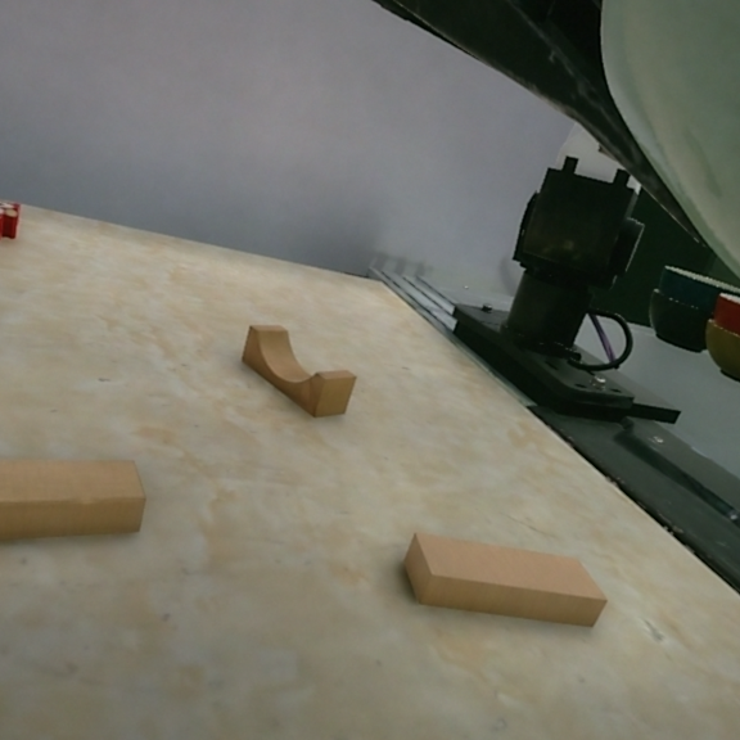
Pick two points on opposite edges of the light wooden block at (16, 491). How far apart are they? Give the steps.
Actual size ≈ 2.9 cm
Endpoints: (16, 459), (16, 539)
Apparent size = 539 − 459 = 80 px
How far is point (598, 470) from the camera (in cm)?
41.1
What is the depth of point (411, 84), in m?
0.75
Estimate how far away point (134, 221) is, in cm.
72.8
